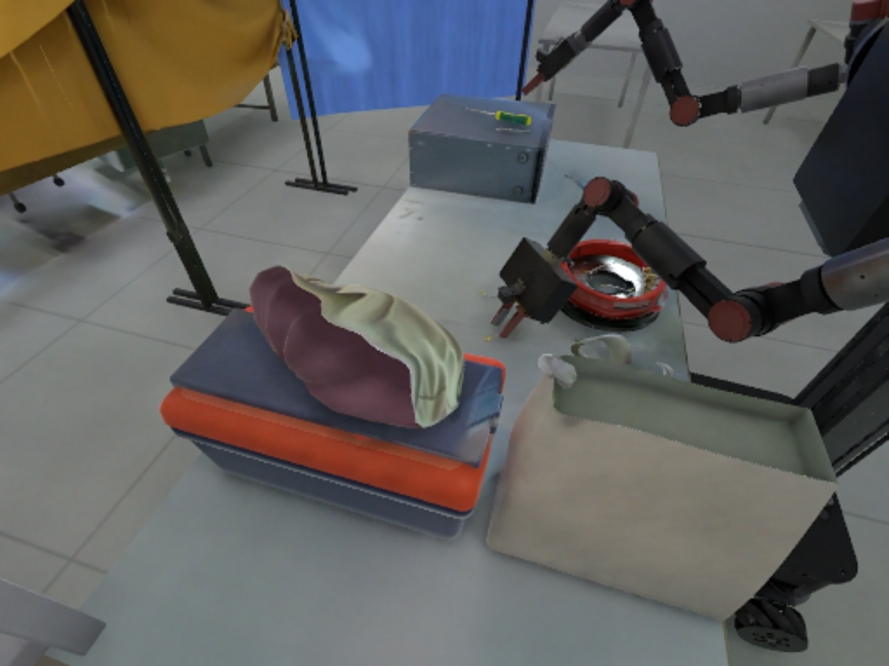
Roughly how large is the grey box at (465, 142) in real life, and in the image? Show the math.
Physical size ~ 37.7 cm
Endpoints: (408, 134), (546, 154)
Size in the image = sqrt((546 - 408)**2 + (154 - 134)**2) = 139 px
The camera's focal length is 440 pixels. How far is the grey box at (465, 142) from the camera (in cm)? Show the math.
Distance from the camera = focal length * physical size / size in the image = 440 * 37.7 / 139 = 119.3 cm
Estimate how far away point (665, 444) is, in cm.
42.3
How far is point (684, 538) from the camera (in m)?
0.47
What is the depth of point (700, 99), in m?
1.03
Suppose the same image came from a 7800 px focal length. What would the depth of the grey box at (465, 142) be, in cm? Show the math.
Distance from the camera = focal length * physical size / size in the image = 7800 * 37.7 / 139 = 2115.5 cm
